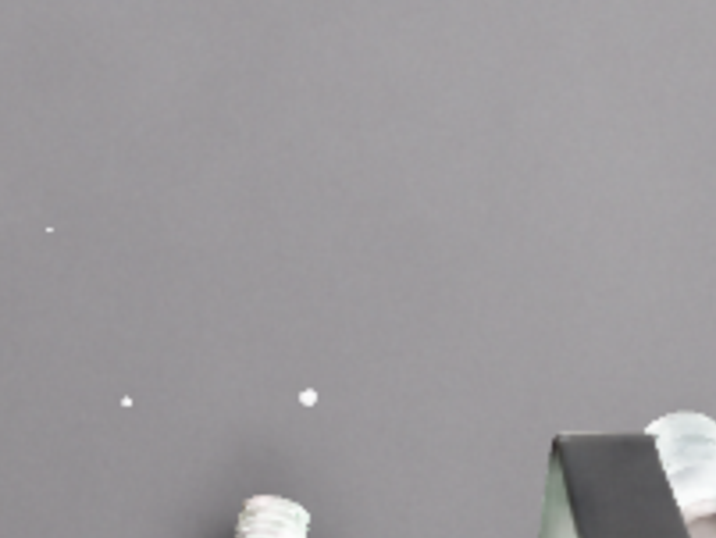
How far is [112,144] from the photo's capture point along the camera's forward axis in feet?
0.89

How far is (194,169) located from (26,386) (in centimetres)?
3.3

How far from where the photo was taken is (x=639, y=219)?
0.887 feet

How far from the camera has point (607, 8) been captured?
281 mm

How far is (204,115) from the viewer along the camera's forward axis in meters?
0.27

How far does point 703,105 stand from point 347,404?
58mm

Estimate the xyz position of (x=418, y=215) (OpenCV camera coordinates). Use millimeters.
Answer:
(7, -6, 269)

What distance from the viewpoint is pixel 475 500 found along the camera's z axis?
0.840 feet

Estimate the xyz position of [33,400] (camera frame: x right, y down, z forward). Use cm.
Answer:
(-3.6, 1.5, 25.7)

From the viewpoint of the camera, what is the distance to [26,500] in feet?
0.83

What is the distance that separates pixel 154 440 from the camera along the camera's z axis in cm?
25.6

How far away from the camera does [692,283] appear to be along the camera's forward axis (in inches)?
10.53

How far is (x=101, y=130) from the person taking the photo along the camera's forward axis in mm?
270

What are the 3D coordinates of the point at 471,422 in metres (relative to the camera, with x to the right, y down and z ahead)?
(0.013, 0.017, 0.259)
